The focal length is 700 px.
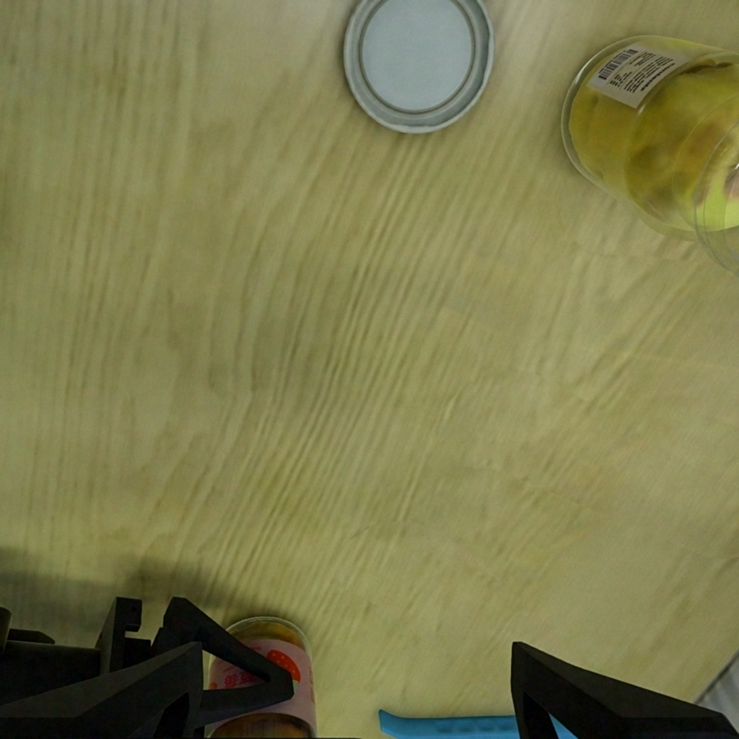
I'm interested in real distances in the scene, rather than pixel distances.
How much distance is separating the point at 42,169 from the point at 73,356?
0.288 feet

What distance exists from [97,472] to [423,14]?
26.9 cm

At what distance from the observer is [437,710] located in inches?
19.98

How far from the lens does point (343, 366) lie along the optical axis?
0.352 metres

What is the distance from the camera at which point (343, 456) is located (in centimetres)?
38.1

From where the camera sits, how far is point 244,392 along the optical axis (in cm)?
35.3

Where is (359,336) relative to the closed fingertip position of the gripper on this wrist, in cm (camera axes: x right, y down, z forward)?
(-0.1, -9.6, 15.5)

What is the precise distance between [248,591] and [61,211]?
244 millimetres

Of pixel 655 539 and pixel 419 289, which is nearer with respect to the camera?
pixel 419 289

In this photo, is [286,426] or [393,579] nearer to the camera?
[286,426]

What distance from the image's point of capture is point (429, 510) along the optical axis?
40.8 cm

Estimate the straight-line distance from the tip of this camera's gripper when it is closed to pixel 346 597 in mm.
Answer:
256

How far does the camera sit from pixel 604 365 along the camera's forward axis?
1.210ft

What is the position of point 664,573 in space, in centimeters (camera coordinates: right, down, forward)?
(19.2, 13.3, 45.8)

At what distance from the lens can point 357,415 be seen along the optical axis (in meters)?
0.368

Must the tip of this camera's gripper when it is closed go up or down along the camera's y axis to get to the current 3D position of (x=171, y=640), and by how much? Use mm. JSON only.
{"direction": "down", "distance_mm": 55}

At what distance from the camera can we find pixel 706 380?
0.381 metres

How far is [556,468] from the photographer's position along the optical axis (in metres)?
0.402

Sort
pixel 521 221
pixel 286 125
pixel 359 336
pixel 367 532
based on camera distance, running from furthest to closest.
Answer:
1. pixel 367 532
2. pixel 359 336
3. pixel 521 221
4. pixel 286 125

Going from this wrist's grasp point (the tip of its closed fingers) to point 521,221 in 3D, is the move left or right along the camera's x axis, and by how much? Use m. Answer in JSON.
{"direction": "right", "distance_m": 0.073}

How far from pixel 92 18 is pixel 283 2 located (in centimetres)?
7.2

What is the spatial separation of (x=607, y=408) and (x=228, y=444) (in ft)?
0.672

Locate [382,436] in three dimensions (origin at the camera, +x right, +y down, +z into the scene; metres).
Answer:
(0.007, 0.036, 0.377)

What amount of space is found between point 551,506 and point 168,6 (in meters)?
0.323

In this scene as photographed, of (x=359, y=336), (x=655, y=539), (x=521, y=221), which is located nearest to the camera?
(x=521, y=221)

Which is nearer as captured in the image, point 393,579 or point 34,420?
point 34,420

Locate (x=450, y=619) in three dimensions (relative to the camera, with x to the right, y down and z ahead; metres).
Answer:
(0.053, 0.163, 0.458)
